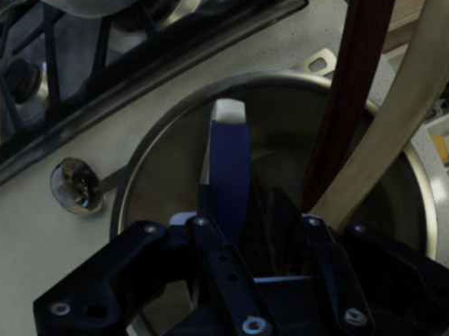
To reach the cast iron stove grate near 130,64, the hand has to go left.
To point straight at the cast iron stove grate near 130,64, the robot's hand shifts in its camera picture up.
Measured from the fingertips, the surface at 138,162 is 6.2 cm away.
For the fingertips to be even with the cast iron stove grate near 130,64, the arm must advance 16.3 cm.
